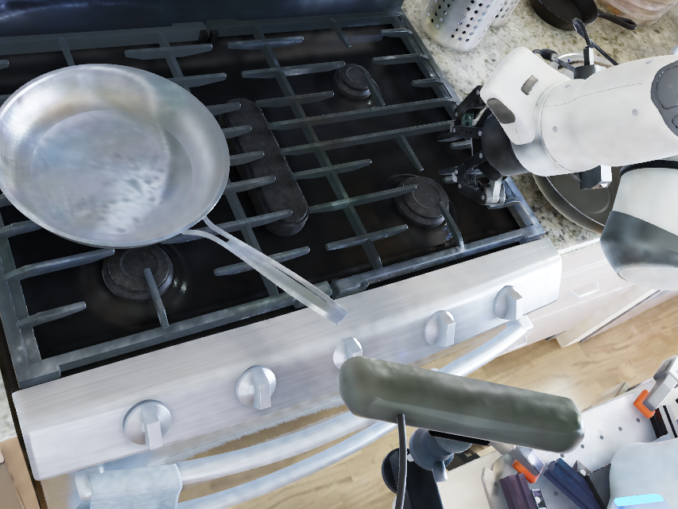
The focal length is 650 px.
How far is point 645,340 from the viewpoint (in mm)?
2256

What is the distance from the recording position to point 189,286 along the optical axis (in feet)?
2.691

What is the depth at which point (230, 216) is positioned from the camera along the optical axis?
0.893m

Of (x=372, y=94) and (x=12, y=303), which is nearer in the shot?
(x=12, y=303)

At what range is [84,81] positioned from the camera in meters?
0.822

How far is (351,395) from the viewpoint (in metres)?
0.414

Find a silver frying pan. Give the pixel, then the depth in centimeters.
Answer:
[141, 135], 83.5 centimeters

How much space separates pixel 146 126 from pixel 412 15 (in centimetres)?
60.6

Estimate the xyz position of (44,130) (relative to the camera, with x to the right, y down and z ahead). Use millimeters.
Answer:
(-361, -153, 793)

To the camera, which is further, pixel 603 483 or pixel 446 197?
pixel 446 197

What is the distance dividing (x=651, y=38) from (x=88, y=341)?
134.1 centimetres

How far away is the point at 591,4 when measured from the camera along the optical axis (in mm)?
1391

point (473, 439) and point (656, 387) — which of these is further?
point (656, 387)

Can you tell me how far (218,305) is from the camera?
32.05 inches

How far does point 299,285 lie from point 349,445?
52.8cm

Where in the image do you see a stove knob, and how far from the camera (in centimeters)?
[445, 324], 85.2 centimeters

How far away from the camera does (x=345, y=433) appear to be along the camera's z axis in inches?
32.96

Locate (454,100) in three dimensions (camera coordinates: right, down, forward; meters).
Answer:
(0.191, -0.255, 1.083)

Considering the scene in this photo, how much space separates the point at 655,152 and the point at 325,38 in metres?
0.707
